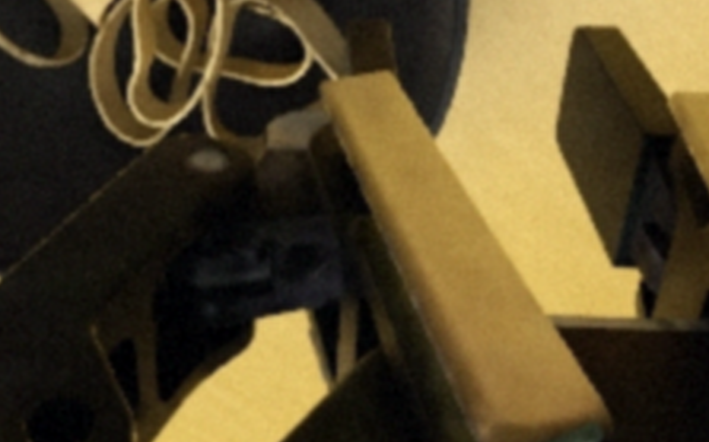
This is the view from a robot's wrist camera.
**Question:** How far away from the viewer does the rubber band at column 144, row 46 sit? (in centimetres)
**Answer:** 25.4 centimetres

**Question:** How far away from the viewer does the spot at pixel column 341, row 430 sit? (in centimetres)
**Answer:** 8.9 centimetres

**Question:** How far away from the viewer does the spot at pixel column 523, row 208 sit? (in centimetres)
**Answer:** 31.5 centimetres

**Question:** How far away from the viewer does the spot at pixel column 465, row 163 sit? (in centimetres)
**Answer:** 30.9 centimetres

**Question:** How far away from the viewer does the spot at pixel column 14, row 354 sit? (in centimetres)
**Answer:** 9.0 centimetres

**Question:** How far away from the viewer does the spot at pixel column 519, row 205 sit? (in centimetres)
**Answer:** 31.4 centimetres

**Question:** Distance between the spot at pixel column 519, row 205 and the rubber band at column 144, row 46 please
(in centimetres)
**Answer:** 12.6 centimetres

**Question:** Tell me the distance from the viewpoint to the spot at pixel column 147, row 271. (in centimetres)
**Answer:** 10.4 centimetres

